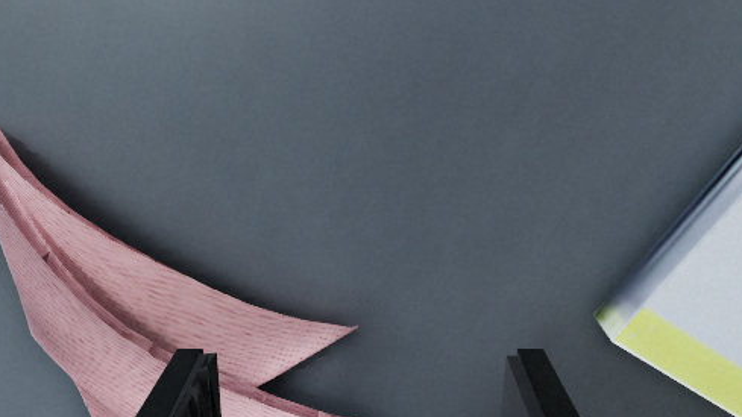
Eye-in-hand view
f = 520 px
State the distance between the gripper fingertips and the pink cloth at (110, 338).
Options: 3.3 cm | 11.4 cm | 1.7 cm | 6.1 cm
11.4 cm
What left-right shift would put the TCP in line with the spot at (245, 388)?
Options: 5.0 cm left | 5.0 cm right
5.0 cm left
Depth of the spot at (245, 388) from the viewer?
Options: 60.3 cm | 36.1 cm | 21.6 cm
21.6 cm
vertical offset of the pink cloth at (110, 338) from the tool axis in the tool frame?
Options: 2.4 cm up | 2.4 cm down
2.4 cm down
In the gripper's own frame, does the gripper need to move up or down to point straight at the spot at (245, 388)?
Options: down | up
down
